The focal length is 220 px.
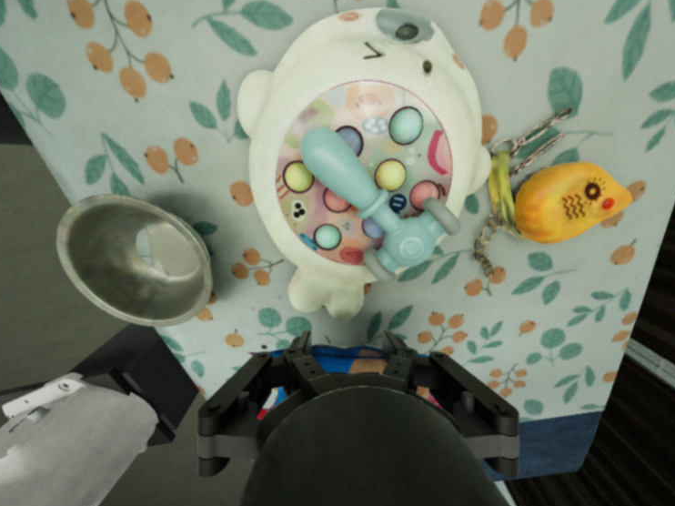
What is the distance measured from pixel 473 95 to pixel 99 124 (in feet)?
1.054

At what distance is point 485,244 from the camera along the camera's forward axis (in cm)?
24.0

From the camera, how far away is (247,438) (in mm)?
90

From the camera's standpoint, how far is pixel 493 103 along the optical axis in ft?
0.640

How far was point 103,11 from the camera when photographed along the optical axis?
0.168 meters

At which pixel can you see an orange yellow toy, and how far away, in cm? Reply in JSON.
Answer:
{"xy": [552, 196], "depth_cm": 19.5}

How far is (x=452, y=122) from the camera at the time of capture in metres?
0.159

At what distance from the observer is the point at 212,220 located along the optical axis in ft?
0.768

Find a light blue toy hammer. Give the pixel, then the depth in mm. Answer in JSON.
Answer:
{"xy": [359, 192], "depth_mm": 150}

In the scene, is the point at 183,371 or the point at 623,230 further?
the point at 183,371

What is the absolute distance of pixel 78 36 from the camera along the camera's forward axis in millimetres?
173

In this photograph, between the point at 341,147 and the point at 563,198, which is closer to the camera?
the point at 341,147

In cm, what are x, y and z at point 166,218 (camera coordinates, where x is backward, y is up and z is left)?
(-18.7, 3.0, 14.6)

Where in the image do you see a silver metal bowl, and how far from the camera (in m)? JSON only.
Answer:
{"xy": [173, 298], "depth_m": 0.250}

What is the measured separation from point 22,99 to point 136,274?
174mm

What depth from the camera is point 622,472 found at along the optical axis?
1.567 feet

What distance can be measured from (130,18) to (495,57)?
296 mm

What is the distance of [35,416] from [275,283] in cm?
36.8

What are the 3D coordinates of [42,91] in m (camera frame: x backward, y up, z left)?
(-0.185, 0.138, 0.253)

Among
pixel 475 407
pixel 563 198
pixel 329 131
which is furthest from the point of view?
pixel 563 198
